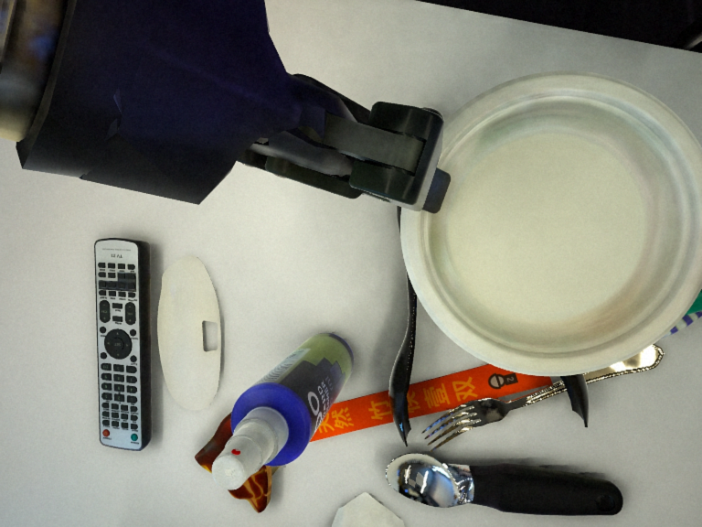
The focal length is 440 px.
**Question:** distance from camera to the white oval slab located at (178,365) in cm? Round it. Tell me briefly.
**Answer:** 42 cm from the camera.

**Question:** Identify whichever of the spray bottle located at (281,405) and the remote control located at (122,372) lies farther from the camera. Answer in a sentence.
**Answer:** The remote control is deeper.

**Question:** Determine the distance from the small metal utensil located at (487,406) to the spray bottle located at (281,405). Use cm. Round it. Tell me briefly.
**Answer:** Somewhere around 19 cm.

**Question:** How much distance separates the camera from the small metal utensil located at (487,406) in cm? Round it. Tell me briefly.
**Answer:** 36 cm or so.

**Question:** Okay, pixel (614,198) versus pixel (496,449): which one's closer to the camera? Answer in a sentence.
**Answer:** It looks like pixel (614,198) is nearer.

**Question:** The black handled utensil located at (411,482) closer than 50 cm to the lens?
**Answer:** yes

